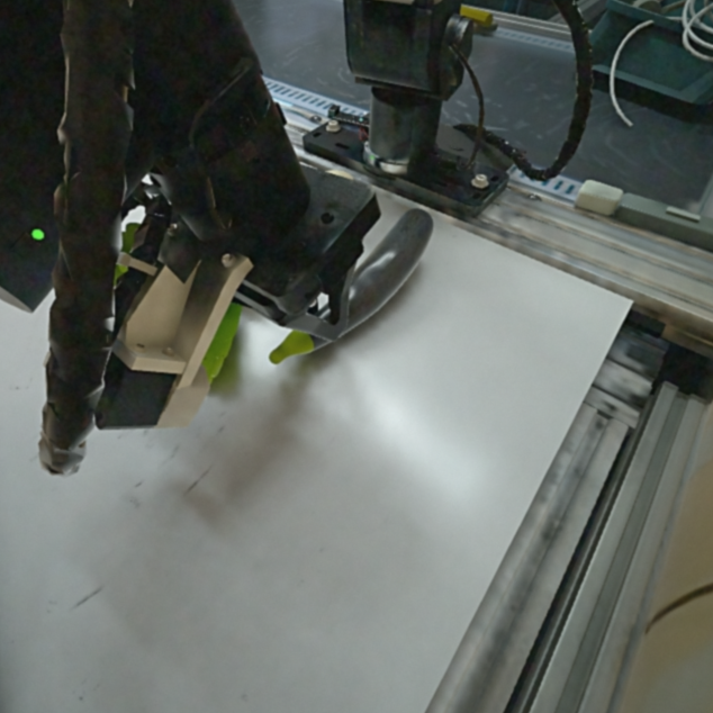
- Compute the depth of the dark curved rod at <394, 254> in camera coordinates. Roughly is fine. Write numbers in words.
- Twelve inches.
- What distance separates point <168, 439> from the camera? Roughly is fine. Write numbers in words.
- Ten inches.
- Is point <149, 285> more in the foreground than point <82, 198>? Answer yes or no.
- No.
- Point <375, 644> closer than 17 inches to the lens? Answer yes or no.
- Yes.
